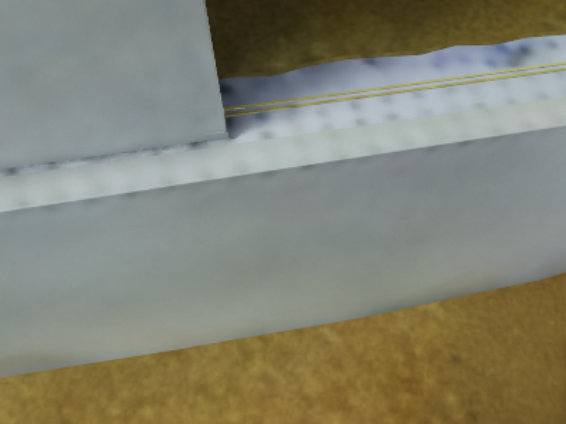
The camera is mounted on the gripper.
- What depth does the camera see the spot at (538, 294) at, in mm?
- I'd say 495 millimeters.
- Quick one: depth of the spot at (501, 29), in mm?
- The camera is 326 millimeters from the spot at (501, 29).
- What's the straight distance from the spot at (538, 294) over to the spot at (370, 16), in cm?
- About 29.1 centimeters.
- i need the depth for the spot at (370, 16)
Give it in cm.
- I'd estimate 33.2 centimeters.
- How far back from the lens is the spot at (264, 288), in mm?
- The spot at (264, 288) sits about 404 millimeters away.
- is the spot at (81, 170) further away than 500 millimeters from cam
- Nope
